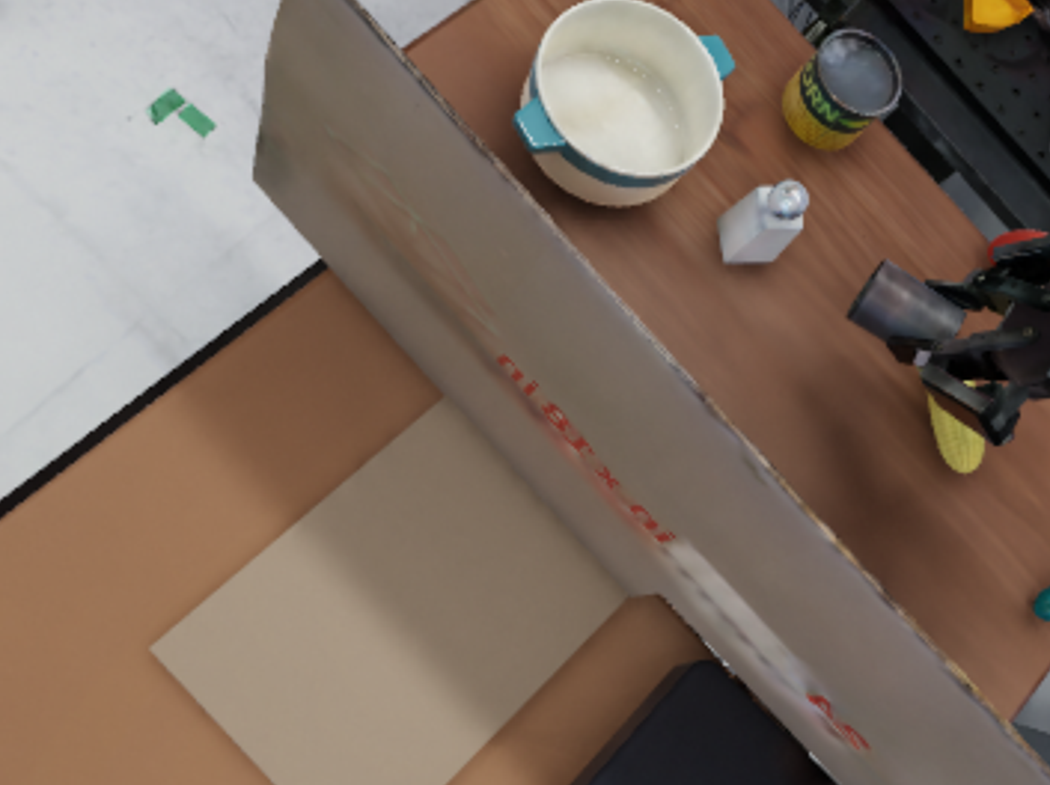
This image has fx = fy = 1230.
Planning a pinch grasp: is the round cream container narrower than the 29cm finger gap?
A. Yes
B. No
A.
How much distance separates the camera from the grey cup at <893, 307>?
A. 75.8cm
B. 121.1cm
A.
Depth to the cardboard sheet at <530, 492>, please.
A. 18.3cm
B. 87.9cm
C. 40.1cm
B.
How far away from the viewer does the round cream container sit?
A. 368.2cm
B. 175.8cm
C. 83.9cm
C.
